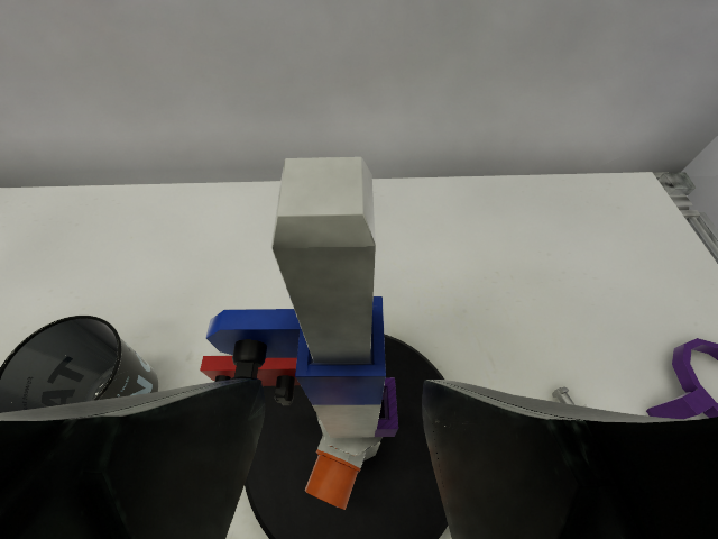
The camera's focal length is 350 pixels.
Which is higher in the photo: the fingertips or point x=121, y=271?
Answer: In the photo, point x=121, y=271 appears higher than the fingertips.
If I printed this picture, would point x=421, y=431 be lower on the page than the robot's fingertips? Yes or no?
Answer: Yes.
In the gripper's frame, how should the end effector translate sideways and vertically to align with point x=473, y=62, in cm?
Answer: The in-plane displacement from the gripper axis to point x=473, y=62 amounts to 13.6 cm to the right and 9.1 cm up.
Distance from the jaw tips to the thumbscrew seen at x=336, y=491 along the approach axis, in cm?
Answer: Roughly 4.6 cm ahead of the tips.
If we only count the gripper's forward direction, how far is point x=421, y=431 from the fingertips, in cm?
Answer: Approx. 11.9 cm.
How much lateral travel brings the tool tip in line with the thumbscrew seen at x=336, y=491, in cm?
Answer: 1.0 cm to the left to line up with the thumbscrew seen at x=336, y=491.
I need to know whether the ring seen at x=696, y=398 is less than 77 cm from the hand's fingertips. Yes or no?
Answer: yes
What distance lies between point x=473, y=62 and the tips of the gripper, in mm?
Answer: I'd put it at 427 mm.
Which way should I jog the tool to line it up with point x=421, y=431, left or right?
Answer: Confirmed: right.
